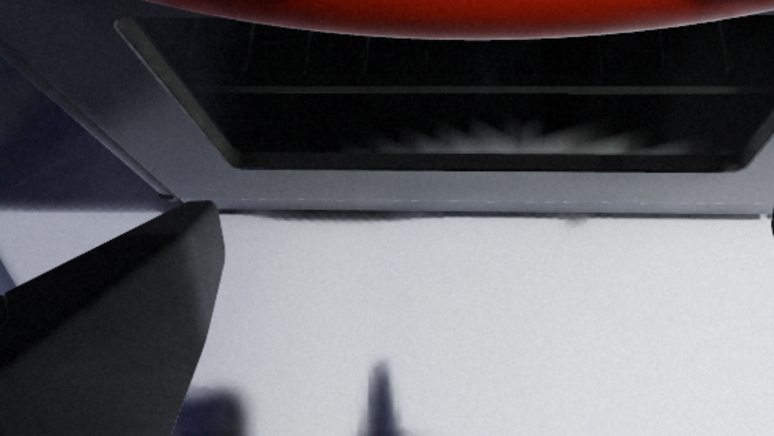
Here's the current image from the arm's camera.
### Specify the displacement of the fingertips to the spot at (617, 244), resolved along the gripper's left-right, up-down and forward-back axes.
10.2 centimeters to the right, 17.0 centimeters down and 27.0 centimeters forward

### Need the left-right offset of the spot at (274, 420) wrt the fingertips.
9.8 centimeters to the left

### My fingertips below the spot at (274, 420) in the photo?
no

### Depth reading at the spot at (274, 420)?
39.6 centimeters

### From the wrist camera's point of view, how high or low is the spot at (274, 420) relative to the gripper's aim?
24.3 centimeters down

